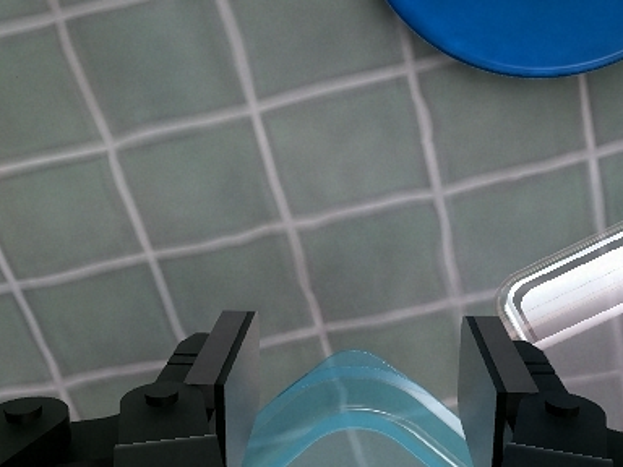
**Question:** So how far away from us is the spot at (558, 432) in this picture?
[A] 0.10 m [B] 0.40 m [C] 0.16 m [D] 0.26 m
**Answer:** A

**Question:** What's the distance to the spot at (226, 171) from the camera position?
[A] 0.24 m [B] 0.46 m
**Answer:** A

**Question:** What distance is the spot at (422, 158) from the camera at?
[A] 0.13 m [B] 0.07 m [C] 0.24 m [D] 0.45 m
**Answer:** C

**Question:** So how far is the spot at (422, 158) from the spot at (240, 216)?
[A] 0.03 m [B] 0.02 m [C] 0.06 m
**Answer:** C

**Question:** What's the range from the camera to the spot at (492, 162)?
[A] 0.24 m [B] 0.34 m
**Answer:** A

